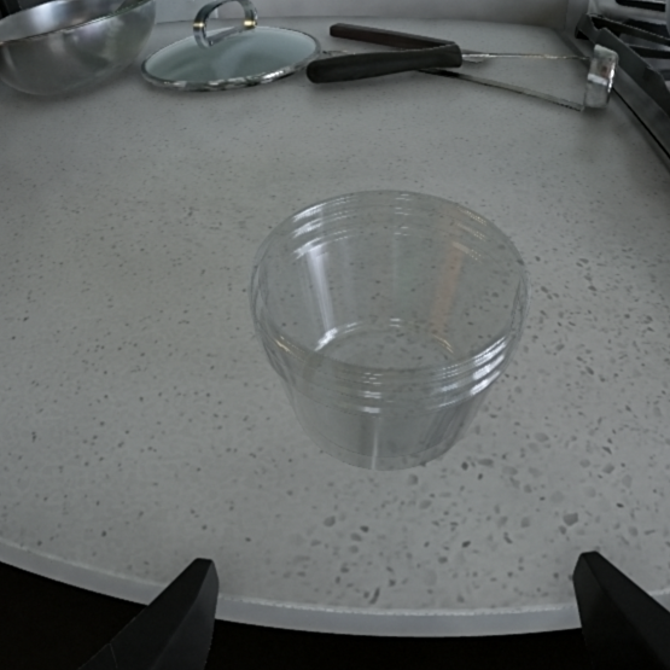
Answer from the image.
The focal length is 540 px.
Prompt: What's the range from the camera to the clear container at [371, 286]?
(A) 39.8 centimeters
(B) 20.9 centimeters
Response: B

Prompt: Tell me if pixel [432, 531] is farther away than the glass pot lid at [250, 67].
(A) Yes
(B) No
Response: B

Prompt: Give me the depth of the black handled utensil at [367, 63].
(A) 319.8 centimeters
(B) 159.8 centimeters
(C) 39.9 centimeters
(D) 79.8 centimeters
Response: C

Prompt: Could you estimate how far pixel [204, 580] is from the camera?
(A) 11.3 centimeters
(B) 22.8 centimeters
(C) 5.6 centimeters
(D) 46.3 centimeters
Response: A

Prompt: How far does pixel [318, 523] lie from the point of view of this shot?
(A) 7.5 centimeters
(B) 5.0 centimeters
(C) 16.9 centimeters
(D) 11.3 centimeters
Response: C

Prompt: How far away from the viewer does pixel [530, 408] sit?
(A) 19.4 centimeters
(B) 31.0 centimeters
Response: A

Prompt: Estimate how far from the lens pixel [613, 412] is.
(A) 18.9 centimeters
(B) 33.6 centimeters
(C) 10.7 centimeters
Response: A

